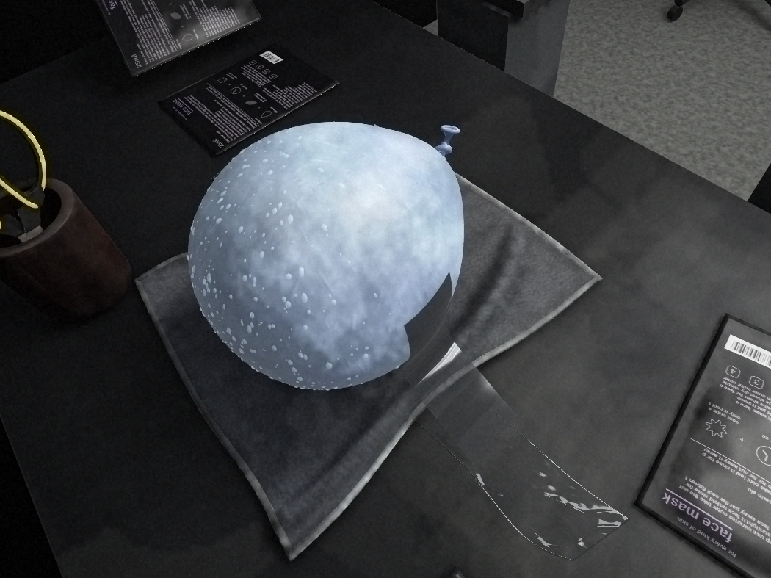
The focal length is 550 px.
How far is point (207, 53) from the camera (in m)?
0.743
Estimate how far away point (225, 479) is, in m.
0.391
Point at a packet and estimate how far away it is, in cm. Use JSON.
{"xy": [200, 2], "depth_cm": 70.7}
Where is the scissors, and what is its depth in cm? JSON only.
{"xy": [37, 197], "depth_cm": 43.9}
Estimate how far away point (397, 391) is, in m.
0.415
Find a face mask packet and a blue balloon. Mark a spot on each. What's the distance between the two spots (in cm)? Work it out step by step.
Face mask packet: pixel (256, 100), depth ≈ 65.9 cm
Blue balloon: pixel (286, 217), depth ≈ 30.8 cm
Difference across the image ≈ 17.3 cm
Depth difference = 65.9 - 30.8 = 35.1 cm
Total distance = sqrt(difference across the image^2 + depth difference^2) = sqrt(17.3^2 + 35.1^2) = 39.1 cm
